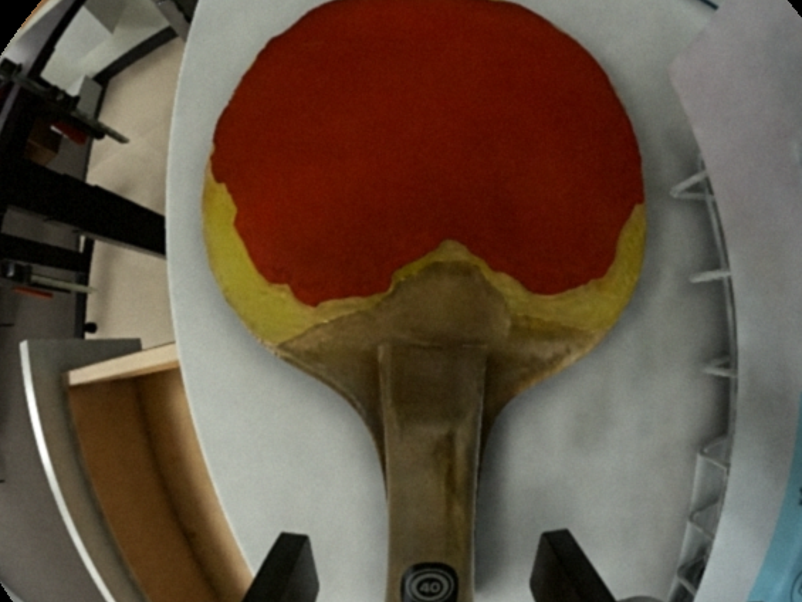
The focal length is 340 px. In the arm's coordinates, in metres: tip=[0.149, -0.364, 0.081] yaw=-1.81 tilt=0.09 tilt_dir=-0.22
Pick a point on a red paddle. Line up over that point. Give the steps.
Red paddle: pixel (463, 227)
Spot straight below the gripper: (425, 548)
Gap right in the picture ≈ 0.011 m
Gap up in the picture ≈ 0.086 m
Picture right, in the arm's axes = (cos(yaw), sin(yaw)) = (cos(-1.81), sin(-1.81)) = (-0.237, -0.972)
Picture up, in the arm's axes = (-sin(yaw), cos(yaw)) = (0.972, -0.237)
Move = gap right × picture right + gap up × picture up = 0.011 × (-0.237, -0.972) + 0.086 × (0.972, -0.237) = (0.081, -0.031) m
Target = tip + move = (0.149, -0.364) + (0.081, -0.031) = (0.230, -0.395) m
Length of the move = √(0.081² + (-0.031)²) = 0.087 m
Lined up before moving (within 0.02 m)? 0.087 ≥ 0.02, so no
